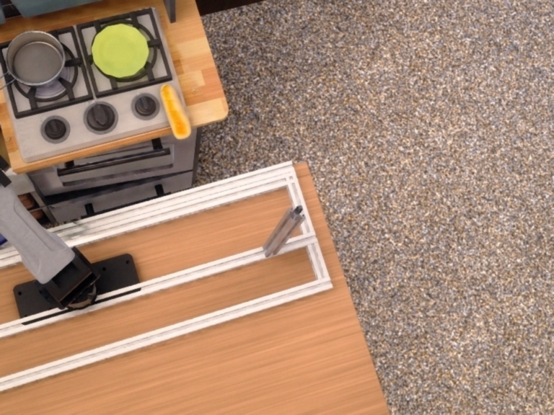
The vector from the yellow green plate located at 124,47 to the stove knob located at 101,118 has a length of 0.13 m.
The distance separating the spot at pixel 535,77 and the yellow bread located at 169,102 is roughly 1.12 m.
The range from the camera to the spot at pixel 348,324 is 1.48 m.
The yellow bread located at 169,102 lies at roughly 1.48 m from the camera.
